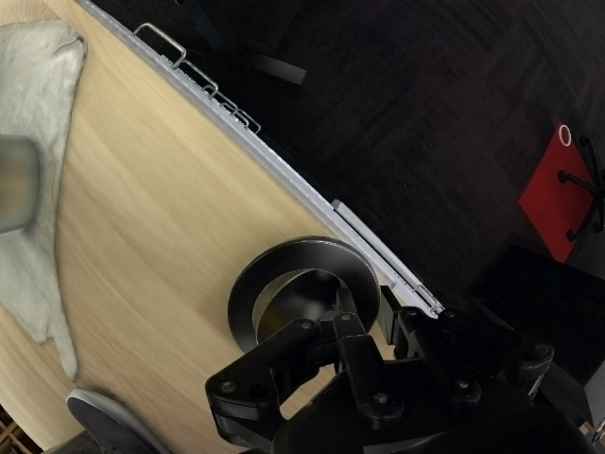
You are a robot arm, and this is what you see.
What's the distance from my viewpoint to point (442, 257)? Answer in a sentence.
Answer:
Seen from the camera, point (442, 257) lies at a depth of 106.7 cm.
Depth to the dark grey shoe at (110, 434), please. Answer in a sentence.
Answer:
The dark grey shoe at (110, 434) appears at a camera distance of 17.1 cm.
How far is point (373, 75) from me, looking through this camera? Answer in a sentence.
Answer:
As far as I can tell, point (373, 75) is 94.2 cm from the camera.
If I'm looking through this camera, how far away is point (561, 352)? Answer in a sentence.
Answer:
The depth of point (561, 352) is 50.4 cm.
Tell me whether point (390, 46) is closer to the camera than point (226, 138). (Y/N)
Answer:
N
